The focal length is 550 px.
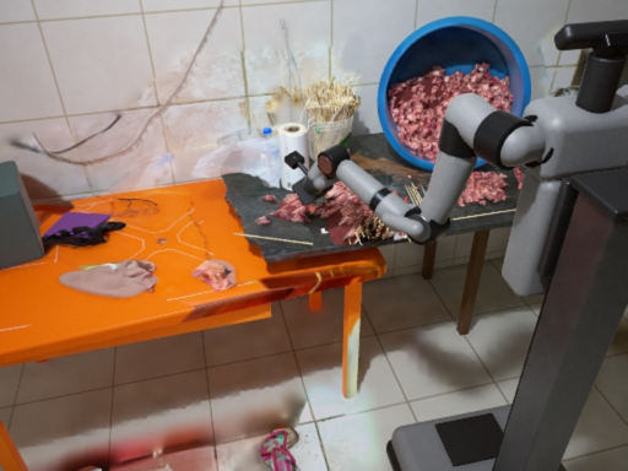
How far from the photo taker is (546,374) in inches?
45.58

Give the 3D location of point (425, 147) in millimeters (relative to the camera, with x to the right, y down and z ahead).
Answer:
(393, -311, 1942)

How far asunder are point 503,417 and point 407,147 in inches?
37.56

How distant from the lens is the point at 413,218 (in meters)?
1.197

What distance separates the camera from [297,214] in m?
1.688

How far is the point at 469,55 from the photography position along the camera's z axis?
1952 millimetres

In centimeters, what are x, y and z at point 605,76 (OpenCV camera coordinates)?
(49.0, -26.7, 92.2)

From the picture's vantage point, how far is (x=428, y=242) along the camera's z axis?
1.197 meters

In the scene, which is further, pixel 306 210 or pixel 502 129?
pixel 306 210

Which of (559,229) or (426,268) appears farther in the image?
(426,268)

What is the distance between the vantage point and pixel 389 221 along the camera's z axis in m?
1.226

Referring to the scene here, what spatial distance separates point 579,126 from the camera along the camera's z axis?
3.128 ft

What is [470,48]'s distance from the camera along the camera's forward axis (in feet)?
6.369

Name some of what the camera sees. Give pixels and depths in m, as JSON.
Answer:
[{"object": "blue plastic bowl", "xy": [472, 34], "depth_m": 1.922}, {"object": "crumpled rag", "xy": [125, 275], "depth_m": 1.602}]

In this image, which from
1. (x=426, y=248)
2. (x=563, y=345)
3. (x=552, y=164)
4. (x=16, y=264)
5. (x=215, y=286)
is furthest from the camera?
(x=426, y=248)

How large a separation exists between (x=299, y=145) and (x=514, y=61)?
2.424 ft

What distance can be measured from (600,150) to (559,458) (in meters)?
0.766

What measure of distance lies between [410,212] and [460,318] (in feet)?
4.056
